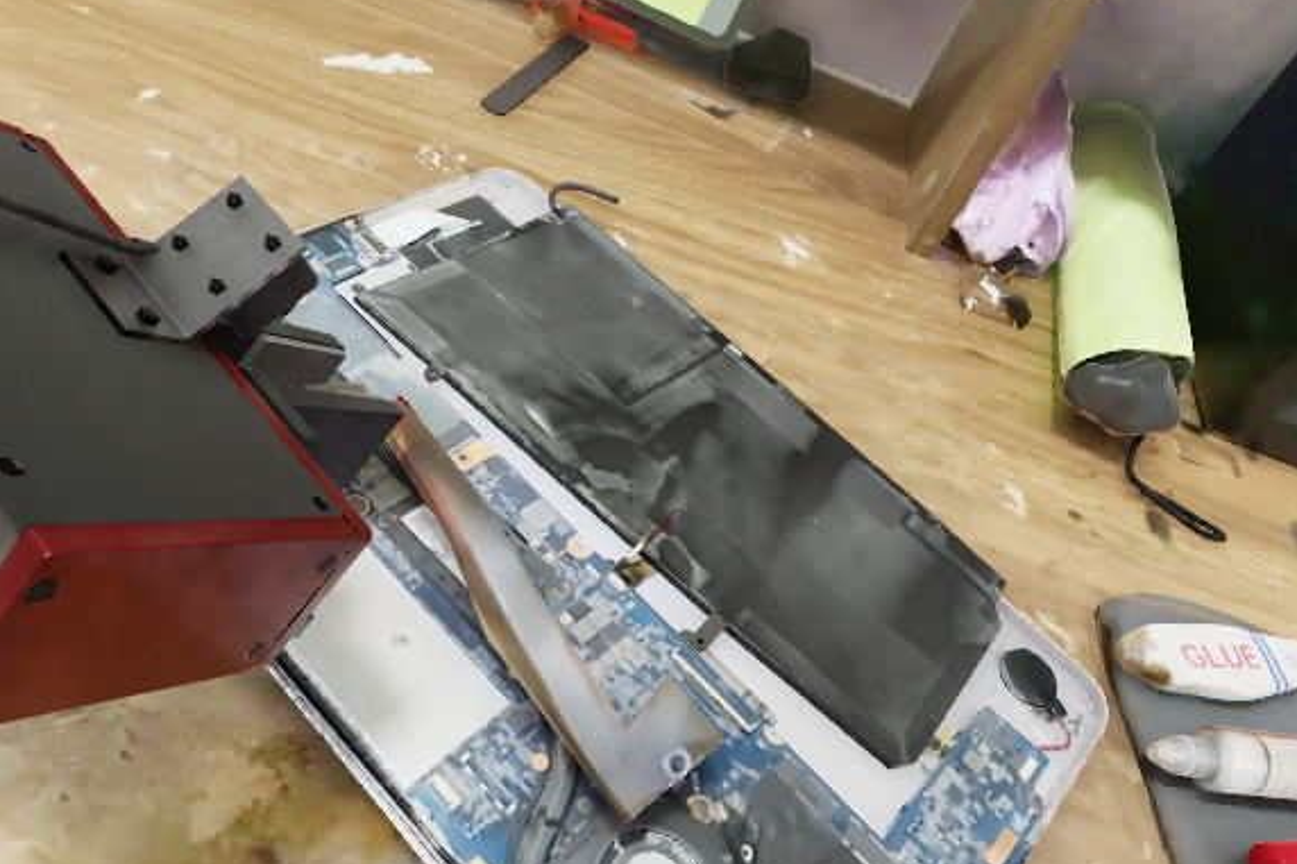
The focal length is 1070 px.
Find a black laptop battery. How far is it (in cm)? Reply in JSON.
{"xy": [905, 606], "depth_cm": 38.6}
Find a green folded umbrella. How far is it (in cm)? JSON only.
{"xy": [1130, 286], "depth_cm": 51.5}
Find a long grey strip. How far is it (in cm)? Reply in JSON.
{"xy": [490, 579], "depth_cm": 31.9}
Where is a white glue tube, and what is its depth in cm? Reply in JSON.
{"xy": [1187, 654], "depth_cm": 41.7}
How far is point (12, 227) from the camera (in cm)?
23.2
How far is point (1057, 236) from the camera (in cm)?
55.8
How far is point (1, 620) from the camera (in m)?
0.17
